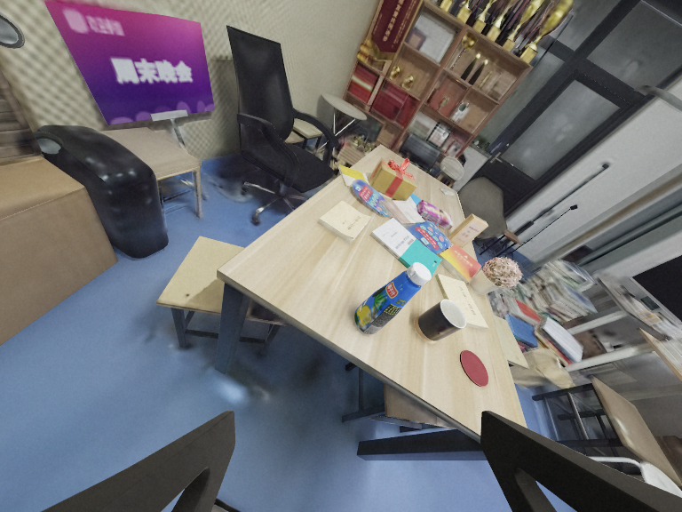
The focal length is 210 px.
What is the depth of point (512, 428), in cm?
6.2
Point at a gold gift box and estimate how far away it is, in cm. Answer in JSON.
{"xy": [390, 186], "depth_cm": 106.1}
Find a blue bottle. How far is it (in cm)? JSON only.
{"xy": [400, 295], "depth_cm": 41.0}
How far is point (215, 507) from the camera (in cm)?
59.4
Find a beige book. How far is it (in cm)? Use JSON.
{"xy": [335, 220], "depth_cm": 72.7}
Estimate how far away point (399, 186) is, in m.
1.057
